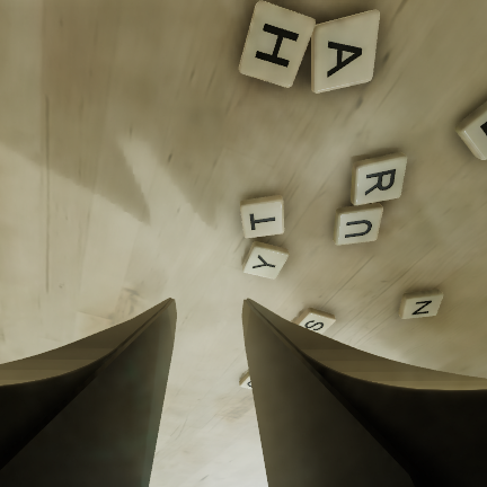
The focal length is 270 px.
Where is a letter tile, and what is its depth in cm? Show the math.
Pixel: (333, 61)
Edge pixels: (311, 51), (375, 51)
Span in pixels = 375 - 311 = 64 px
Actual span ~ 2.0 cm
Distance from the camera = focal length * actual span / span in pixels = 270 * 2.0 / 64 = 8.4 cm
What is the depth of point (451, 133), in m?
0.105
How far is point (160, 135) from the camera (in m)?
0.109
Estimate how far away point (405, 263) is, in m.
0.144
